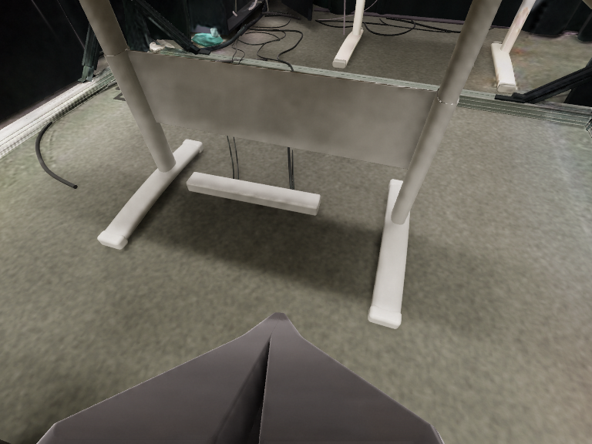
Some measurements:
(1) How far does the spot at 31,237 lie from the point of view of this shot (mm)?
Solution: 796 mm
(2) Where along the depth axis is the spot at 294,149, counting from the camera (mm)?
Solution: 1022 mm
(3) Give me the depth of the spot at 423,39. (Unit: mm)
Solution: 1621 mm
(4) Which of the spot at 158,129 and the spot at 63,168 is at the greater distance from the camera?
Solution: The spot at 63,168
